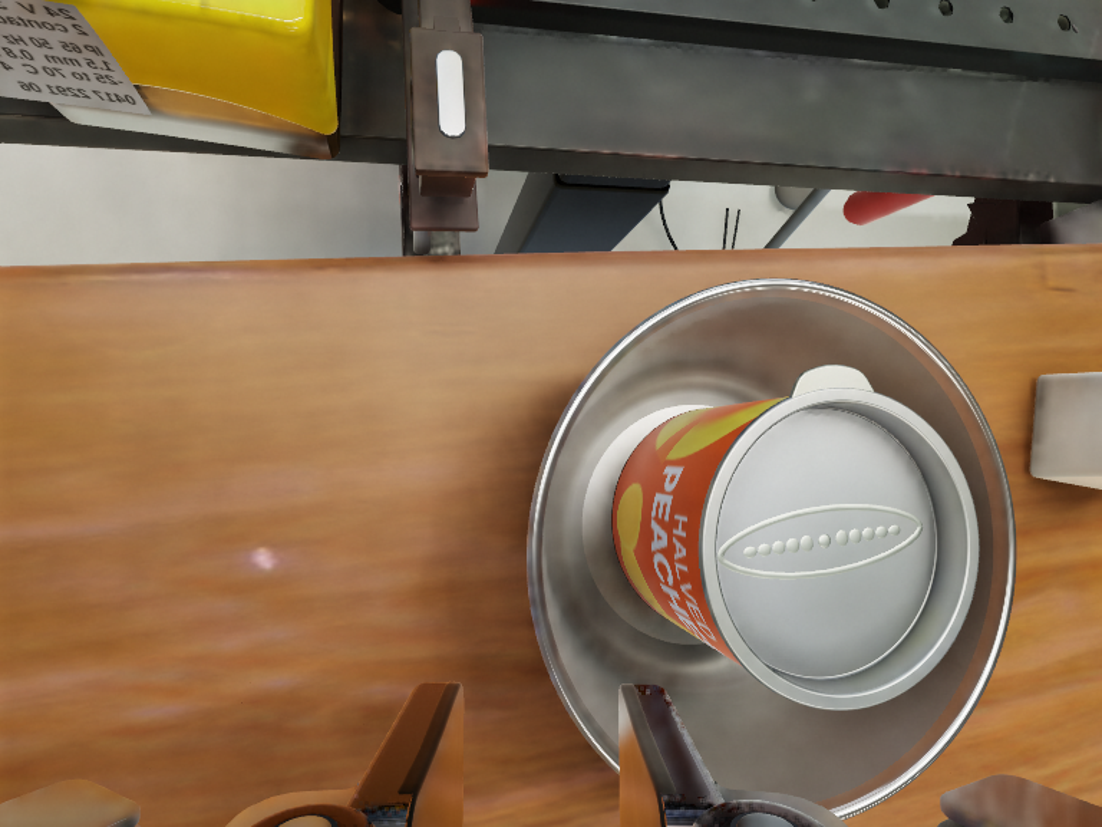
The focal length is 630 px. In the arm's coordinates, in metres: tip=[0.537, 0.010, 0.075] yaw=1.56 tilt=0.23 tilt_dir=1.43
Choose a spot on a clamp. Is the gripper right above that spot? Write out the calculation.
Clamp: pixel (452, 139)
Going straight down, the gripper lands at: (478, 615)
Error right in the picture: about -0.010 m
Error up in the picture: about 0.113 m
Picture right, in the arm's axes = (cos(yaw), sin(yaw)) = (cos(1.56), sin(1.56)) = (0.011, 1.000)
Picture up, in the arm's axes = (-sin(yaw), cos(yaw)) = (-1.000, 0.011)
Move = error right * picture right + error up * picture up = -0.010 * (0.011, 1.000) + 0.113 * (-1.000, 0.011) = (-0.113, -0.009) m
Goal = tip + move = (0.537, 0.010) + (-0.113, -0.009) = (0.424, 0.001) m
Length of the move = sqrt((-0.113)^2 + (-0.009)^2) = 0.113 m
Lined up (within 0.02 m)? 0.113 >= 0.02, so no
